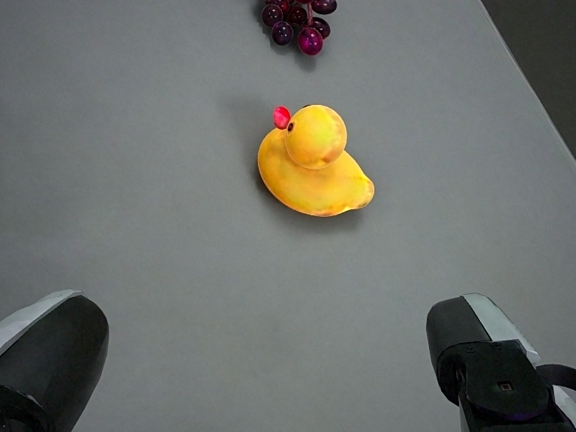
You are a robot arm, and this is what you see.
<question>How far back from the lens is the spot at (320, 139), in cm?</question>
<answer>31.5</answer>
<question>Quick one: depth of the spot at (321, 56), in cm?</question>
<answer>42.8</answer>
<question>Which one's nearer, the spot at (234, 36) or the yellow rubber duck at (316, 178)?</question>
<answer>yellow rubber duck at (316, 178)</answer>
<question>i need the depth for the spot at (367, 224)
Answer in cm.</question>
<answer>39.1</answer>
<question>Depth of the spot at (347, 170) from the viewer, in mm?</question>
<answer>359</answer>
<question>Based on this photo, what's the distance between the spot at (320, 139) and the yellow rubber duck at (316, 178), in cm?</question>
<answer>3.9</answer>
